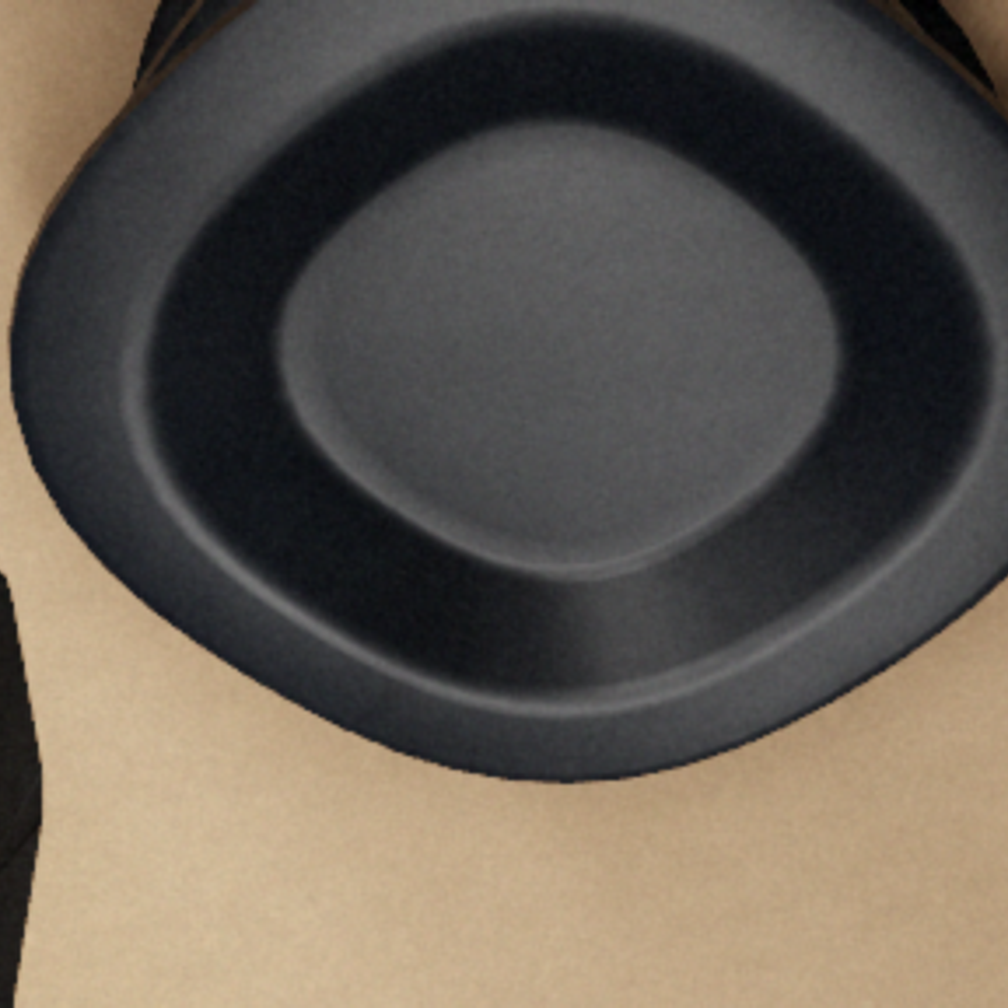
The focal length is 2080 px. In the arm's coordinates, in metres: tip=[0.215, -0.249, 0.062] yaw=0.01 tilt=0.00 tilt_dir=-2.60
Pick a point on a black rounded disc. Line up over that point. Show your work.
Black rounded disc: at (586, 334)
Spot straight below the gripper: (598, 270)
Error right in the image ≈ 0.000 m
Error up in the image ≈ -0.005 m
Image right, in the arm's axes = (cos(yaw), sin(yaw)) = (cos(0.01), sin(0.01)) = (1.000, 0.010)
Image up, in the arm's axes = (-sin(yaw), cos(yaw)) = (-0.010, 1.000)
Move = error right × image right + error up × image up = 0.000 × (1.000, 0.010) + (-0.005) × (-0.010, 1.000) = (0.000, -0.005) m
New position = tip + move = (0.215, -0.249) + (0.000, -0.005) = (0.215, -0.254) m
Length of the move = √(0.000² + (-0.005)²) = 0.005 m
Lined up before the move (within 0.02 m)? 0.005 < 0.02, so yes
